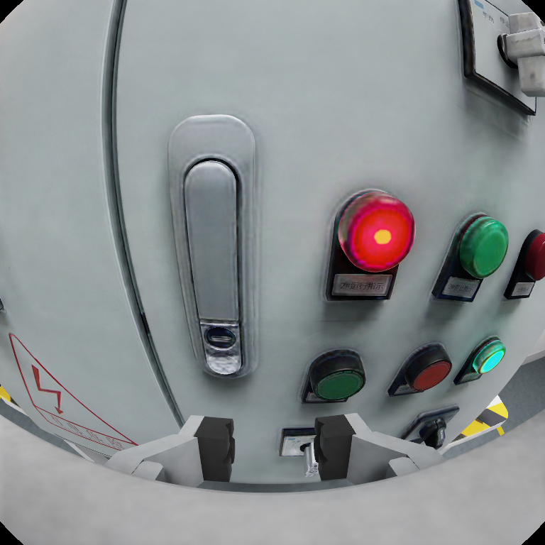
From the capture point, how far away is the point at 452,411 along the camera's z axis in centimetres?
16.5

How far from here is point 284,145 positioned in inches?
3.12

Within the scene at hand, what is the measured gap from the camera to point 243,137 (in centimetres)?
7.2

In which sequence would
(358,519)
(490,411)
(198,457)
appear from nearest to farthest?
(358,519) → (198,457) → (490,411)

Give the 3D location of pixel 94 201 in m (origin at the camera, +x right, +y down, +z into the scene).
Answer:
(-0.075, -0.030, 0.086)

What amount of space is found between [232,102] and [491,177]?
0.115m

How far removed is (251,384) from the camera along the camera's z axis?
0.453 feet

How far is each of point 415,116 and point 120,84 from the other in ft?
0.362

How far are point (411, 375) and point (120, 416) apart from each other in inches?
8.98

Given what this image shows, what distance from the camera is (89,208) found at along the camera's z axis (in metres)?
0.087

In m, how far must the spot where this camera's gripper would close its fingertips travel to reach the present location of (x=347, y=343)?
0.062

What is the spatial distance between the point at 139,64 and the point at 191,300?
0.097 metres

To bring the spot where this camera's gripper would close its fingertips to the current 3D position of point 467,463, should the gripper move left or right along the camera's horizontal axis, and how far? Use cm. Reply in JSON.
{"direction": "right", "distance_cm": 3.5}

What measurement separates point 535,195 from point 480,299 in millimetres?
70

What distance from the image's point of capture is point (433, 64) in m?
0.060

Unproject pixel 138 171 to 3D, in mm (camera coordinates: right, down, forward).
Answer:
(-51, -38, 81)

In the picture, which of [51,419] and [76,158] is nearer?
[76,158]

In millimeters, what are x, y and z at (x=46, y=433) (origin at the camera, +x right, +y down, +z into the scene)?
(-1306, 933, 834)

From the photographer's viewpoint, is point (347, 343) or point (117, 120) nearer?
point (117, 120)

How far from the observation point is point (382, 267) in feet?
0.285

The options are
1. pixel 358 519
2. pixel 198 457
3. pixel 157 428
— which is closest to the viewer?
pixel 358 519

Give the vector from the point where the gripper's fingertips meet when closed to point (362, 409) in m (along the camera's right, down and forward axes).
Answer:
(0.064, 0.041, 0.078)

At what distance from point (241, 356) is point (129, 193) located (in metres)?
0.091

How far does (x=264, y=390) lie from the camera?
141mm

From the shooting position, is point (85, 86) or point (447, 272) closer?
point (85, 86)

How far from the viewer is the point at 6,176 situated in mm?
74

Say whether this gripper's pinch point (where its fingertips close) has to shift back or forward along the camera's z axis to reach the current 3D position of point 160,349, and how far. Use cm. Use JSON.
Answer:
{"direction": "forward", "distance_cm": 4.6}
